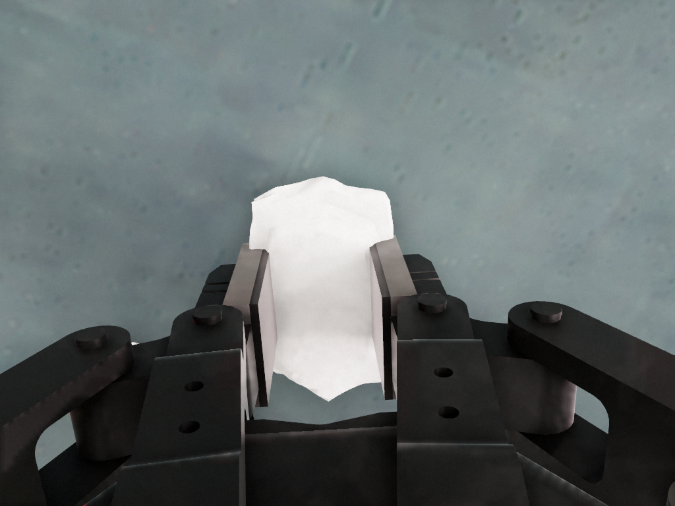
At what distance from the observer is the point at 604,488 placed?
0.330 feet

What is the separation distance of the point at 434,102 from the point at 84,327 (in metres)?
0.119

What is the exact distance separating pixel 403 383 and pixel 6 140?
142mm

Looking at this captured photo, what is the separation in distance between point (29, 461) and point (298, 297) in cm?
7.0

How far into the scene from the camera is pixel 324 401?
0.697 feet

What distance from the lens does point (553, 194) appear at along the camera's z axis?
0.191 metres

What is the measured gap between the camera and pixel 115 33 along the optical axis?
172mm

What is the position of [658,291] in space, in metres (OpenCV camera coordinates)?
(0.096, 0.011, 0.203)

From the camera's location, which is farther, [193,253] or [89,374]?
[193,253]

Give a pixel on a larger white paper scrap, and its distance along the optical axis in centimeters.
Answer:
[337, 218], 15.0 centimeters

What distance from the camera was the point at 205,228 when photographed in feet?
0.626

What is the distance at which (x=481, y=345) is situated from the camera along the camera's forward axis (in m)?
0.094

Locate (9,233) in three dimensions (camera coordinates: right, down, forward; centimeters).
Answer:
(-9.1, -0.5, 18.9)

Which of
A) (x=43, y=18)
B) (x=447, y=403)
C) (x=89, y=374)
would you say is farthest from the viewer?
(x=43, y=18)

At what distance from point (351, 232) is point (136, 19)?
79mm

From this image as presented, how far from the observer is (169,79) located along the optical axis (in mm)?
176

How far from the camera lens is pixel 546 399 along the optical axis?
111mm

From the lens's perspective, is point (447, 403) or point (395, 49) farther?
point (395, 49)
